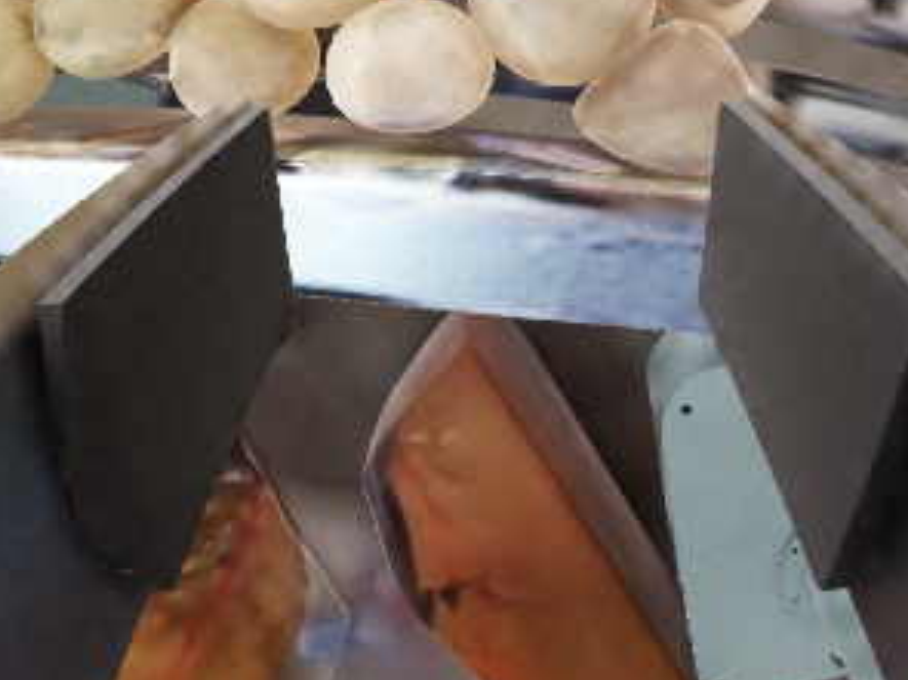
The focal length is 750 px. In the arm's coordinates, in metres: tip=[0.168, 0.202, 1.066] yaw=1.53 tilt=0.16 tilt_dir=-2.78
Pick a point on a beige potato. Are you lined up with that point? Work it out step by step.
Beige potato: pixel (595, 7)
Spot straight below the gripper: (549, 50)
Error right in the image ≈ 0.015 m
Error up in the image ≈ 0.027 m
Image right, in the arm's axes = (cos(yaw), sin(yaw)) = (cos(1.53), sin(1.53)) = (0.041, 0.999)
Image up, in the arm's axes = (-sin(yaw), cos(yaw)) = (-0.999, 0.041)
Move = error right × image right + error up × image up = 0.015 × (0.041, 0.999) + 0.027 × (-0.999, 0.041) = (-0.026, 0.016) m
Target = tip + move = (0.168, 0.202) + (-0.026, 0.016) = (0.142, 0.218) m
Distance to move = √((-0.026)² + 0.016²) = 0.031 m
Lined up (within 0.02 m)? 0.031 ≥ 0.02, so no
